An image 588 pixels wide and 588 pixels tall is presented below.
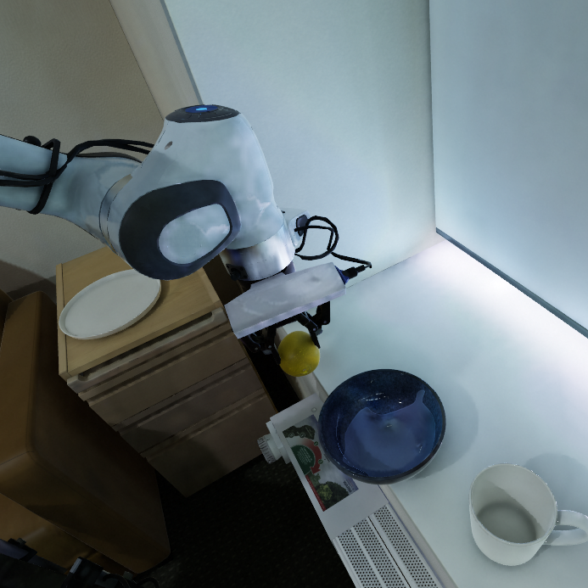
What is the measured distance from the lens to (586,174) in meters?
0.517

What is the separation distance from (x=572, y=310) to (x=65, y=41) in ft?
4.914

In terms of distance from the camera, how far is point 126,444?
142.8 cm

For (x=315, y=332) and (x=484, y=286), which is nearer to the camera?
(x=315, y=332)

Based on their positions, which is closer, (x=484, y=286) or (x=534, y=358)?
(x=534, y=358)

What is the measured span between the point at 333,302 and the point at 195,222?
1.785 feet

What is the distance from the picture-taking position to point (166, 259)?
1.331 ft

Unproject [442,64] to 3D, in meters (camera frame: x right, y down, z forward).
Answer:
(0.259, -0.380, 0.707)

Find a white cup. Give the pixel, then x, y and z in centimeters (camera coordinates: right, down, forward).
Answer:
(508,527), at (27.4, 29.7, 47.3)

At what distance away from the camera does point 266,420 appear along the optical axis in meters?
1.371

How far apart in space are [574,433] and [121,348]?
0.958 meters

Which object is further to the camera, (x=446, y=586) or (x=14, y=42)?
(x=14, y=42)

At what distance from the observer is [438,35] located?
69.2 cm

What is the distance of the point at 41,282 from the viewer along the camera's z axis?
1.664m

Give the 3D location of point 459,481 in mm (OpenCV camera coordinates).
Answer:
(237, 267, 542)

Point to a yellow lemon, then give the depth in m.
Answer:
[302, 356], 0.613 m

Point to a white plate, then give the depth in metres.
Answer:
(94, 310), 1.191 metres

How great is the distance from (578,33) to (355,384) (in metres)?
0.538

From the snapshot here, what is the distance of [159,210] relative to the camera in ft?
1.277

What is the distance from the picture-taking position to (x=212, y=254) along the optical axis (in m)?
0.431

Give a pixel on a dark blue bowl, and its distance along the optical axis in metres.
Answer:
(371, 429), 0.635 metres
